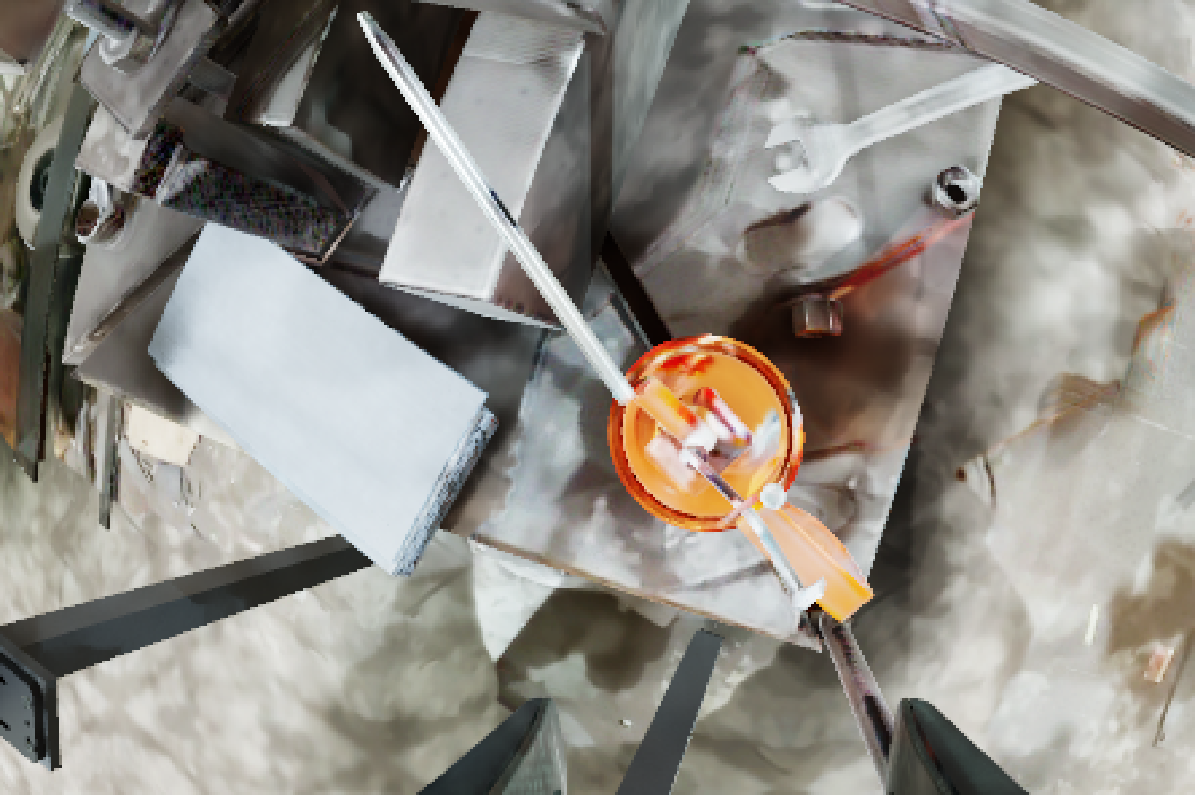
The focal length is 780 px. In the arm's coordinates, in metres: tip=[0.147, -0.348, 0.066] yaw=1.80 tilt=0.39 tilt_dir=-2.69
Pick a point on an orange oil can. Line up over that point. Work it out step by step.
Orange oil can: at (707, 414)
Spot straight below the gripper: (769, 546)
Gap right in the picture ≈ -0.020 m
Gap up in the picture ≈ 0.043 m
Picture right, in the arm's axes = (cos(yaw), sin(yaw)) = (cos(1.80), sin(1.80)) = (-0.227, 0.974)
Picture up, in the arm's axes = (-sin(yaw), cos(yaw)) = (-0.974, -0.227)
Move = gap right × picture right + gap up × picture up = -0.020 × (-0.227, 0.974) + 0.043 × (-0.974, -0.227) = (-0.037, -0.029) m
Target = tip + move = (0.147, -0.348) + (-0.037, -0.029) = (0.110, -0.377) m
Distance to move = √((-0.037)² + (-0.029)²) = 0.047 m
Already lined up (within 0.02 m)? 0.047 ≥ 0.02, so no
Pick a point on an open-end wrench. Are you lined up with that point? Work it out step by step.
Open-end wrench: at (828, 159)
Spot straight below the gripper: (769, 546)
Gap right in the picture ≈ 0.026 m
Gap up in the picture ≈ 0.161 m
Picture right, in the arm's axes = (cos(yaw), sin(yaw)) = (cos(1.80), sin(1.80)) = (-0.227, 0.974)
Picture up, in the arm's axes = (-sin(yaw), cos(yaw)) = (-0.974, -0.227)
Move = gap right × picture right + gap up × picture up = 0.026 × (-0.227, 0.974) + 0.161 × (-0.974, -0.227) = (-0.163, -0.011) m
Target = tip + move = (0.147, -0.348) + (-0.163, -0.011) = (-0.016, -0.359) m
Distance to move = √((-0.163)² + (-0.011)²) = 0.163 m
Lined up (within 0.02 m)? 0.163 ≥ 0.02, so no
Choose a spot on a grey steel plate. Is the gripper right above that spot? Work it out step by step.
Grey steel plate: at (248, 318)
Spot straight below the gripper: (769, 546)
Gap right in the picture ≈ -0.264 m
Gap up in the picture ≈ 0.097 m
Picture right, in the arm's axes = (cos(yaw), sin(yaw)) = (cos(1.80), sin(1.80)) = (-0.227, 0.974)
Picture up, in the arm's axes = (-sin(yaw), cos(yaw)) = (-0.974, -0.227)
Move = gap right × picture right + gap up × picture up = -0.264 × (-0.227, 0.974) + 0.097 × (-0.974, -0.227) = (-0.035, -0.279) m
Target = tip + move = (0.147, -0.348) + (-0.035, -0.279) = (0.112, -0.627) m
Distance to move = √((-0.035)² + (-0.279)²) = 0.281 m
Lined up (within 0.02 m)? 0.281 ≥ 0.02, so no
